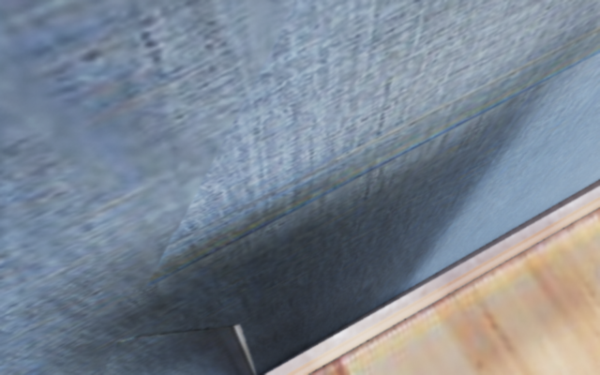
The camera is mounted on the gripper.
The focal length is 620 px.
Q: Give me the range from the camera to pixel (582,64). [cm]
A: 29.1 centimetres
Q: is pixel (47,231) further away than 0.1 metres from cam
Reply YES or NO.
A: YES
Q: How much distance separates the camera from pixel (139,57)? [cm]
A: 12.4 centimetres
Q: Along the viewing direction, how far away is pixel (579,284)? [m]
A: 0.186 metres
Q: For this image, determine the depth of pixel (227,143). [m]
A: 0.175 metres
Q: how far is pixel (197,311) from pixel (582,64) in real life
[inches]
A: 8.7 inches
